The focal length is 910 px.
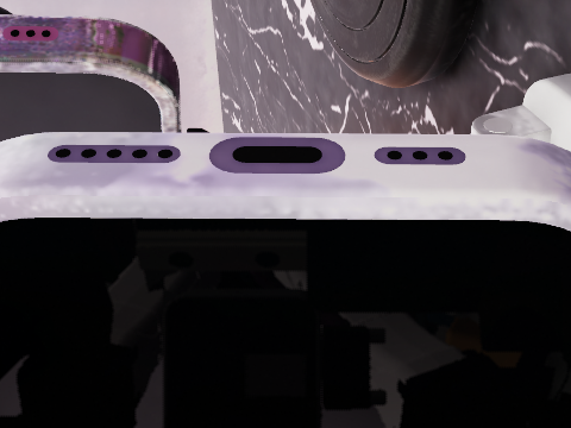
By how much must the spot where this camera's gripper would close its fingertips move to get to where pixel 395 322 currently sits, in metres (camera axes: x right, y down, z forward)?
(0.012, -0.004, -0.014)

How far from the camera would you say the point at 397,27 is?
261 millimetres

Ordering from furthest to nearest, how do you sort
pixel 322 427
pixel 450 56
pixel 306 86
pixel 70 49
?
pixel 306 86, pixel 450 56, pixel 70 49, pixel 322 427

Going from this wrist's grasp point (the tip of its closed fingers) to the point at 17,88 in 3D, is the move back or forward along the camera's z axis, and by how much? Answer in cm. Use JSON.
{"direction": "forward", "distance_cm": 4.7}

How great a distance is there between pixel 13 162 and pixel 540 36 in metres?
0.167

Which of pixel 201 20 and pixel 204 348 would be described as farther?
pixel 201 20

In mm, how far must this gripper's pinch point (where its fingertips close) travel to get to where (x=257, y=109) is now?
406

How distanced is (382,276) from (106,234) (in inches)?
1.09

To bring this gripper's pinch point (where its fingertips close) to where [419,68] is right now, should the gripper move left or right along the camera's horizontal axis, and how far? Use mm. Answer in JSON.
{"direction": "right", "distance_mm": 40}

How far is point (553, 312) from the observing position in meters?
0.094

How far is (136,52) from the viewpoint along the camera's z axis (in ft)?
0.507

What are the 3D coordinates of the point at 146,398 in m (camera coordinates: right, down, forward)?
(-0.016, 0.021, 0.104)

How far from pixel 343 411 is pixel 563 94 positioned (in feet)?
0.408

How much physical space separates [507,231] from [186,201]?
3.1 centimetres

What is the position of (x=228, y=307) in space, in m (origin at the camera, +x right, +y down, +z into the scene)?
(-0.006, 0.010, 0.095)

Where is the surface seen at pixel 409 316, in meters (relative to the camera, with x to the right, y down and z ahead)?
(0.013, 0.011, 0.095)

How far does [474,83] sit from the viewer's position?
0.863ft

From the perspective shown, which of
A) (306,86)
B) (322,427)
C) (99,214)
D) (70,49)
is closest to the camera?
(99,214)

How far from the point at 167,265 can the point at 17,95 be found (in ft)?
0.263

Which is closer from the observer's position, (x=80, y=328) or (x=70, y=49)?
(x=80, y=328)

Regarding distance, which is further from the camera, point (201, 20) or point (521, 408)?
point (201, 20)

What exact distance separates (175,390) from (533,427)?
42 millimetres

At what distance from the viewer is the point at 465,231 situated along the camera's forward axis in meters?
0.088

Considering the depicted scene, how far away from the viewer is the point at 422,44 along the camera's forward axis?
0.258m

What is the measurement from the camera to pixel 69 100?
0.161 m

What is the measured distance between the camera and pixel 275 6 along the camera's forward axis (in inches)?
16.94

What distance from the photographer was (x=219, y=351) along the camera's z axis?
9.9cm
